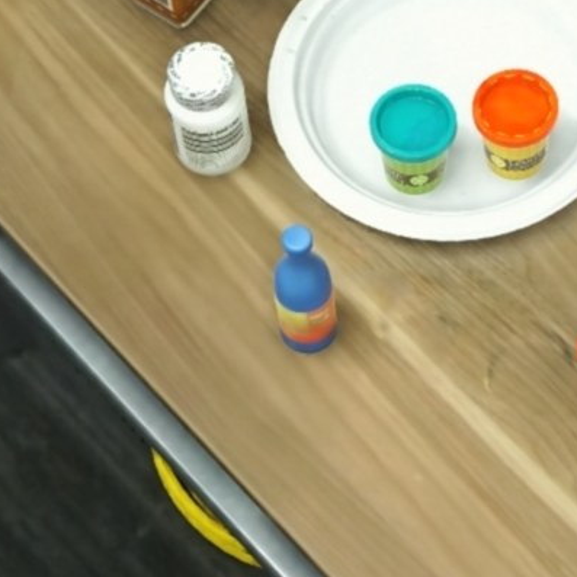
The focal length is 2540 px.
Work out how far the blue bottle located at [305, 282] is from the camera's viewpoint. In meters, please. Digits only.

1.40

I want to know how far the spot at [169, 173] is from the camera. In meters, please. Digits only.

1.52

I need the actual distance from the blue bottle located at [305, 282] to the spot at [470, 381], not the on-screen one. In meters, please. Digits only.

0.12

